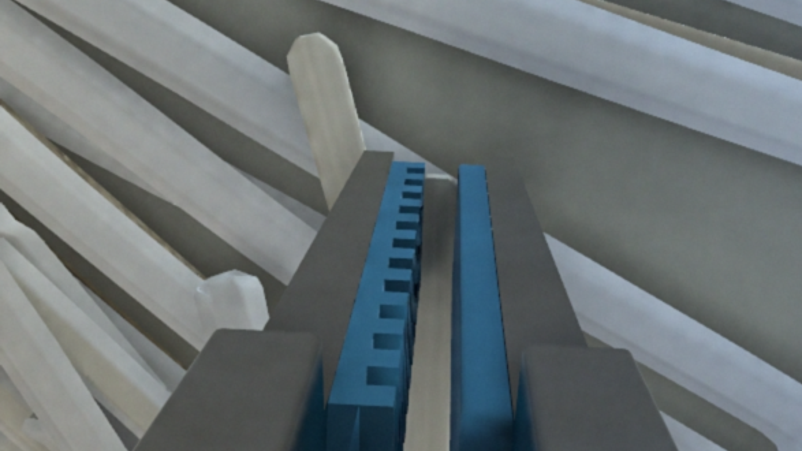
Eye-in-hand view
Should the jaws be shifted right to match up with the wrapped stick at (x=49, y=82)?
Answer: Nope.
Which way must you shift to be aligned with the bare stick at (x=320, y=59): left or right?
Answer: Left.
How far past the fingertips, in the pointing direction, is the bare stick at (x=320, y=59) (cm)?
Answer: 1.0 centimetres.
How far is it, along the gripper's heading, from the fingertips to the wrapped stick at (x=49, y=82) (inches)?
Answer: 0.5 inches.
